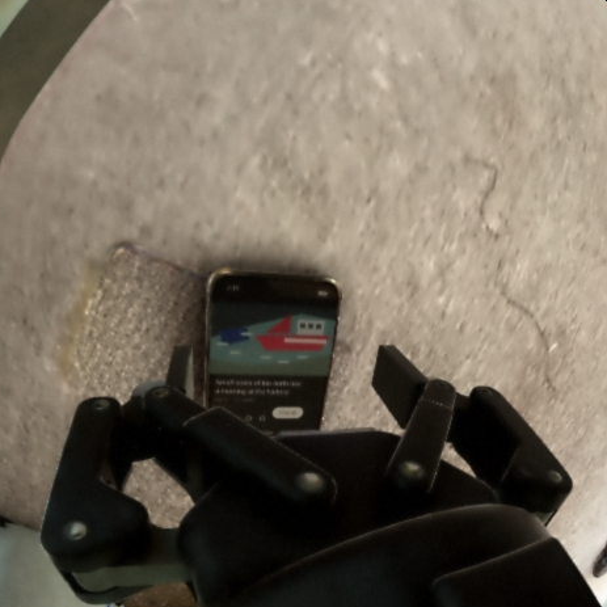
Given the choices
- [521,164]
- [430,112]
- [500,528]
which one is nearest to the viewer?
[500,528]

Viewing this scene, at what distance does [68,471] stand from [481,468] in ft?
0.436

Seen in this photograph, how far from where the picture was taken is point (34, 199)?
0.494 ft

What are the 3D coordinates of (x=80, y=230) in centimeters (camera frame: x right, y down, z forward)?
(-11.4, -4.3, 16.1)

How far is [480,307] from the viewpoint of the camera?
0.238 meters

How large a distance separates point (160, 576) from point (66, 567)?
2.1 centimetres

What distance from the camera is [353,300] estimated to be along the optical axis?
0.689 feet

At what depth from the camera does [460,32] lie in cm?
19.7

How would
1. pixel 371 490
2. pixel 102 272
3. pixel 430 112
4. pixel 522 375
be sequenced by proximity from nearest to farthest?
pixel 371 490
pixel 102 272
pixel 430 112
pixel 522 375

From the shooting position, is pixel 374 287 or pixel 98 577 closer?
pixel 98 577

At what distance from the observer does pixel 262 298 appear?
0.606 feet

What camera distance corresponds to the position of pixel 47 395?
0.170 metres

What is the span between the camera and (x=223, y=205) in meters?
0.181

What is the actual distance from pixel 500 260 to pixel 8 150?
318mm

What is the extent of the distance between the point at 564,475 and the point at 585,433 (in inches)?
14.71

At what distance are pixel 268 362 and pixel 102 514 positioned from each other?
138 mm

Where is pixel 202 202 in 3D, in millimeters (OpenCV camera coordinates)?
(-50, -54, 178)

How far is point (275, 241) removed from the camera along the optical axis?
0.629 feet

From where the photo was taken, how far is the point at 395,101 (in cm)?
19.5

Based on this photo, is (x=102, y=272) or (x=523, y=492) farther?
(x=102, y=272)

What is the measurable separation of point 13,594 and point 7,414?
133 millimetres

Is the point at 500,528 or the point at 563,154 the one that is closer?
the point at 500,528

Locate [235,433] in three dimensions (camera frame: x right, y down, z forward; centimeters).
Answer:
(-1.6, 3.1, 8.2)
